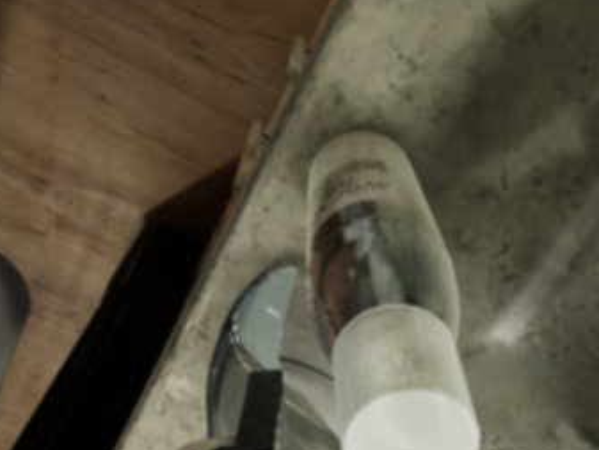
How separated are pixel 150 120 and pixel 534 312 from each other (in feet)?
3.154

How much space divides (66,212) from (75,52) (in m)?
0.287

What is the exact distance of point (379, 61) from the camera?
34.1 cm

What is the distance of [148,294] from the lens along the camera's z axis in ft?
3.472

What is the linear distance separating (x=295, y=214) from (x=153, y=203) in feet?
3.147

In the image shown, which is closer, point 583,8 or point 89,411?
point 583,8

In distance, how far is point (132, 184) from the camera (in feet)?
4.196

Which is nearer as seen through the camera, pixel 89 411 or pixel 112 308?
pixel 89 411

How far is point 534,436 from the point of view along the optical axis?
417mm

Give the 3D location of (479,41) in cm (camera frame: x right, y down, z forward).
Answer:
(8.4, -8.5, 33.7)

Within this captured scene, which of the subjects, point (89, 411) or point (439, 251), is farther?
point (89, 411)

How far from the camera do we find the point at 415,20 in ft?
1.098

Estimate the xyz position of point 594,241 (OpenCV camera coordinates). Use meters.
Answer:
(0.155, 0.009, 0.372)

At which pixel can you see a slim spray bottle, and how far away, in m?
(381, 260), 0.214 m

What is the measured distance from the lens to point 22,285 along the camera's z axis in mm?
1346

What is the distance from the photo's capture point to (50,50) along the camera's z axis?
119.9 centimetres

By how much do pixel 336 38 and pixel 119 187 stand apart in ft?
3.291

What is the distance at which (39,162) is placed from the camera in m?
1.269
